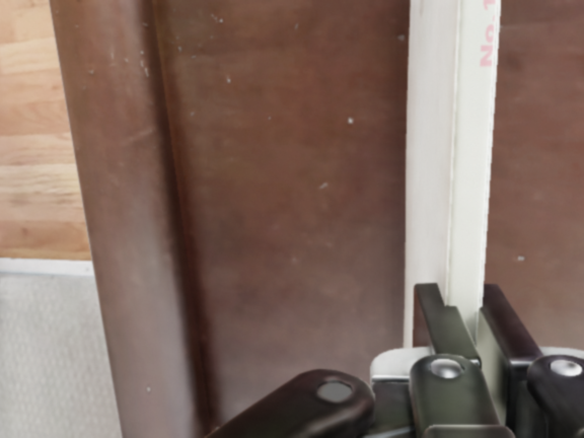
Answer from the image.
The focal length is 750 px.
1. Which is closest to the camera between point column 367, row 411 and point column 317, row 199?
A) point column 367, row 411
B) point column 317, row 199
A) point column 367, row 411
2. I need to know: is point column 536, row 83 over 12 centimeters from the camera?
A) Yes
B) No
A) Yes
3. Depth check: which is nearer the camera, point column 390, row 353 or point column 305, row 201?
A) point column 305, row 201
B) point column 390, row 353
B) point column 390, row 353
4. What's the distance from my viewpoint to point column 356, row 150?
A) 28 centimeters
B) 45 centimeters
A) 28 centimeters
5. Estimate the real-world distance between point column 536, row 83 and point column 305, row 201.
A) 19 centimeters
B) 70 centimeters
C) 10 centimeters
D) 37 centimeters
C) 10 centimeters
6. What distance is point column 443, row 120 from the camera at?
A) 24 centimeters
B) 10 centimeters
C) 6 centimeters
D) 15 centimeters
D) 15 centimeters
